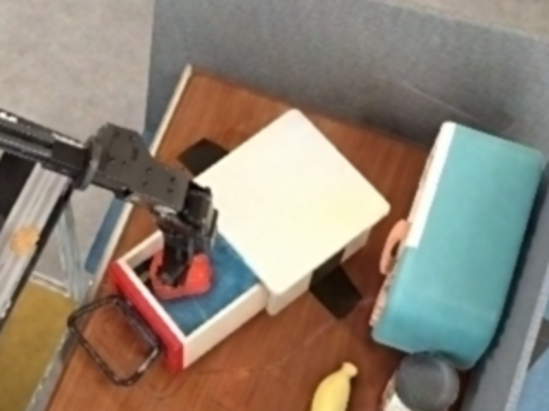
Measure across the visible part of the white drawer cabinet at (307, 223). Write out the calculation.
Physical span ≈ 21.4 cm
Endpoints: (253, 136), (357, 305)
Span in pixels = √((357 − 253)² + (305 − 136)²) = 198 px
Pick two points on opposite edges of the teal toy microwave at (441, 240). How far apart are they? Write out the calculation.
Physical span ≈ 12.4 cm
Endpoints: (395, 225), (516, 265)
Span in pixels = √((516 − 395)² + (265 − 225)²) = 127 px
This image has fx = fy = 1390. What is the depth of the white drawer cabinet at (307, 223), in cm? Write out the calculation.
Depth = focal length × physical span / span in pixels = 1390 × 21.4 / 198 = 150.2 cm
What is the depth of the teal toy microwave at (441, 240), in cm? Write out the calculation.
Depth = focal length × physical span / span in pixels = 1390 × 12.4 / 127 = 135.7 cm
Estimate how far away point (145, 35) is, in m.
2.349
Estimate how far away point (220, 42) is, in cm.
156.9
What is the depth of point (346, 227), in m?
1.399
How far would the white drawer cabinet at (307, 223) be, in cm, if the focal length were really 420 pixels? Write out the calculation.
Depth = focal length × physical span / span in pixels = 420 × 21.4 / 198 = 45.4 cm
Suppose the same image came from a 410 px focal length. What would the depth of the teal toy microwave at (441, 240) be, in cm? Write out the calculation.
Depth = focal length × physical span / span in pixels = 410 × 12.4 / 127 = 40.0 cm
